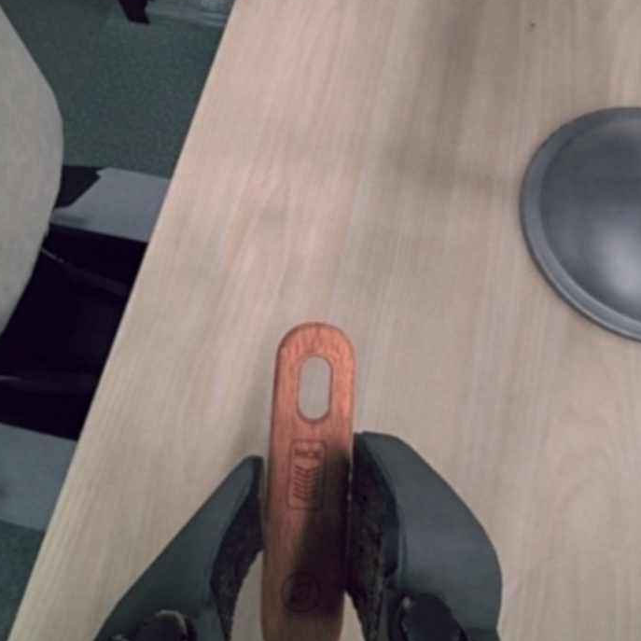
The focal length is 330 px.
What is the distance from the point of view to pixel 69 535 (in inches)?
6.31

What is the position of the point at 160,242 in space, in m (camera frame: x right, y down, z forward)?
(-0.092, -0.045, 0.194)

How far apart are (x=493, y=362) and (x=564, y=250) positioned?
75 mm

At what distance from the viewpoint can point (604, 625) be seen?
5.90 inches

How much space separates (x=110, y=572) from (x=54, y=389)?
2.073ft

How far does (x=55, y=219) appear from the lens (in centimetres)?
55.2

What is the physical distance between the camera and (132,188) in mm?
585

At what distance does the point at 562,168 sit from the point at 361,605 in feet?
0.769

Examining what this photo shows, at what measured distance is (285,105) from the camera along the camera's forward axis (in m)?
0.214

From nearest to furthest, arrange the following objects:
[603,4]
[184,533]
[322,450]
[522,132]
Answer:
[184,533]
[322,450]
[522,132]
[603,4]

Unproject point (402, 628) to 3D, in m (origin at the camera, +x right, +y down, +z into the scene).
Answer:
(0.012, 0.045, 0.047)

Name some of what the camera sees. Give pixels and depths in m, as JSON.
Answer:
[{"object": "brown wooden rice paddle", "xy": [302, 591], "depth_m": 0.094}]

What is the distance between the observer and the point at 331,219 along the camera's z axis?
0.645 ft

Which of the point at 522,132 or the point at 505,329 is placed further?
the point at 522,132

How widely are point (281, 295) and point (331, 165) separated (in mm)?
86

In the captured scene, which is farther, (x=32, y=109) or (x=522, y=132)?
(x=522, y=132)

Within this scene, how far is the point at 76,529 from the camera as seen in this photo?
0.527 feet

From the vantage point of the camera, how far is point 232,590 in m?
0.075
